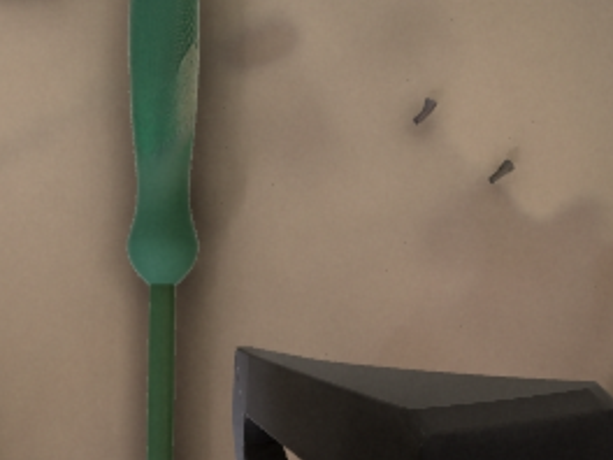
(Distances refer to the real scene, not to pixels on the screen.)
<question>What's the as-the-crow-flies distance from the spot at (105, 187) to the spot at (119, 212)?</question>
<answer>0.9 cm</answer>
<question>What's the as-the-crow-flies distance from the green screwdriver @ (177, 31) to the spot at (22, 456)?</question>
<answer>13.2 cm</answer>
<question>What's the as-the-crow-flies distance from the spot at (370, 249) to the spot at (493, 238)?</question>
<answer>4.2 cm</answer>
